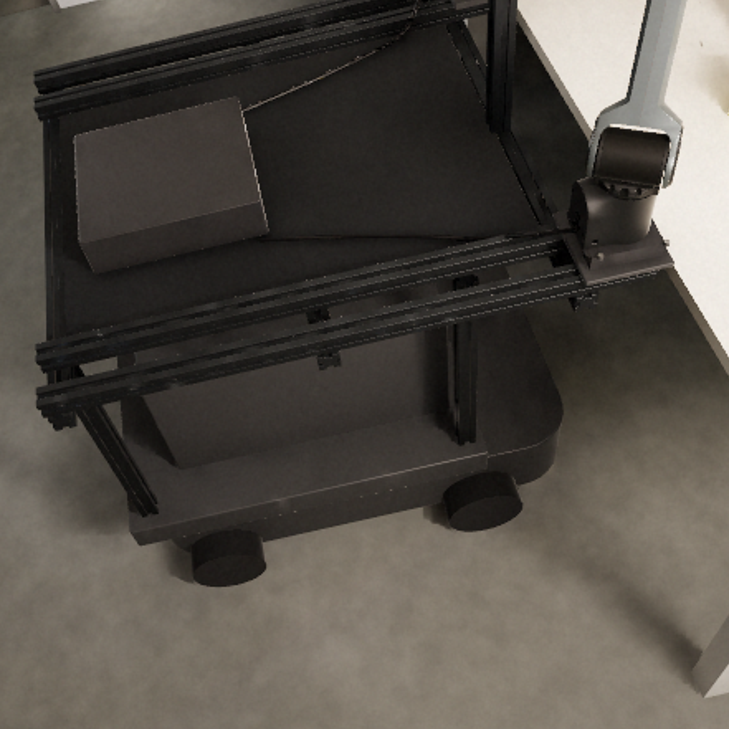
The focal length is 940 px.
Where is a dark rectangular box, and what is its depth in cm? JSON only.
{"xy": [202, 200], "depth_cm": 130.7}
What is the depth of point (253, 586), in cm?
180.6
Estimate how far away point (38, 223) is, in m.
2.506
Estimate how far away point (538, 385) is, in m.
1.742
